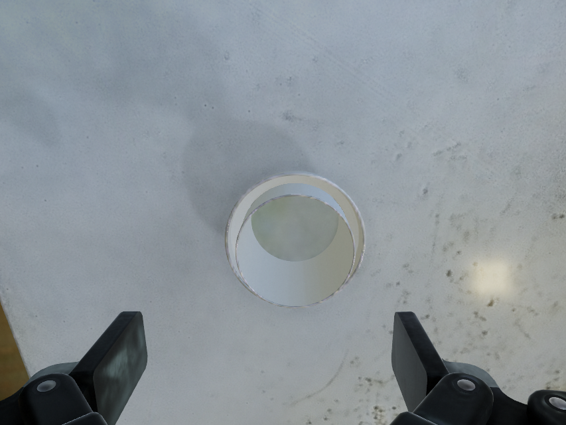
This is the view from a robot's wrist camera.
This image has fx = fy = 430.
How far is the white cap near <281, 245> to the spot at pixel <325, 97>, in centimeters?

Straight line: 9.4 cm.

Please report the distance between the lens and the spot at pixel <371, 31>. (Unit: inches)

9.4 in from the camera.

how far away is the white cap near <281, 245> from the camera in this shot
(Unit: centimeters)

Depth: 27.0 cm.

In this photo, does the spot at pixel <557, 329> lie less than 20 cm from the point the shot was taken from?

no

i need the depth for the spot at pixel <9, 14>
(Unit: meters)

That's 0.239 m.

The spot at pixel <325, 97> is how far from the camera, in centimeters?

It's roughly 24.8 cm from the lens.

